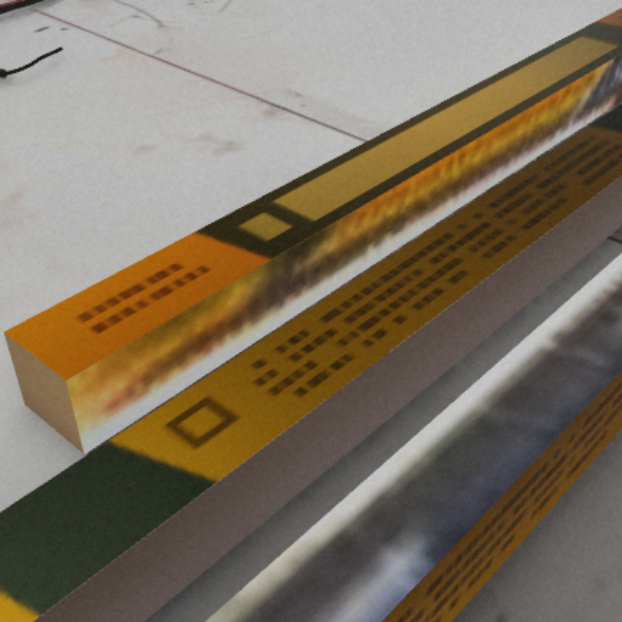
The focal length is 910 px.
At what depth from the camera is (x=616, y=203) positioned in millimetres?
533

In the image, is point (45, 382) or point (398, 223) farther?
point (398, 223)

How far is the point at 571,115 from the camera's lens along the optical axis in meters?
0.64

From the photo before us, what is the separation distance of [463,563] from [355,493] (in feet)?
0.15

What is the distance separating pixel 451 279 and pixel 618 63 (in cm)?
32.1

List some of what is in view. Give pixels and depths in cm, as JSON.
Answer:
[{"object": "tube light box", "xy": [221, 290], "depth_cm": 43.9}]

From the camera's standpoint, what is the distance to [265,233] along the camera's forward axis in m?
0.48

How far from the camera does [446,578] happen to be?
318 millimetres

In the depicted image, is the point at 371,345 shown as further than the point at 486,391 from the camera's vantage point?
Yes

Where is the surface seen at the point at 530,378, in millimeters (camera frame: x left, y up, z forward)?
(-91, -28, 375)

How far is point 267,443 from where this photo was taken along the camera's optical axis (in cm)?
36.0

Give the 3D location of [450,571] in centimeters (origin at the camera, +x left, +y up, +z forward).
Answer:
(-4.8, -9.0, 31.8)

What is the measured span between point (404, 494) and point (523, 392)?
7.4 centimetres

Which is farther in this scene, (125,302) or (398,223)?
(398,223)

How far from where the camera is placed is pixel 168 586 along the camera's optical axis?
1.149ft

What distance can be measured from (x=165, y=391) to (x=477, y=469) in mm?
168

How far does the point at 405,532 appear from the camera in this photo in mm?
316

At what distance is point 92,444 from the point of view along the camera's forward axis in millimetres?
418
